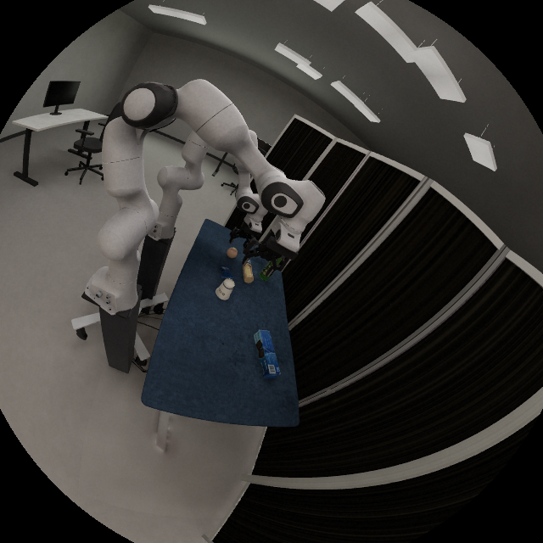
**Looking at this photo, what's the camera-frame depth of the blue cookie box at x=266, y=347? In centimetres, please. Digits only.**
85.3

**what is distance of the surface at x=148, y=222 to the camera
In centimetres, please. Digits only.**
50.4

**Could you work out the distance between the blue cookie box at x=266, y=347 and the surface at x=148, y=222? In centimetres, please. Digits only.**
66.2

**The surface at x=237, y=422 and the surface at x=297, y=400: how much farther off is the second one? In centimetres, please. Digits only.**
19.4

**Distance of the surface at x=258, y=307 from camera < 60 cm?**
No.

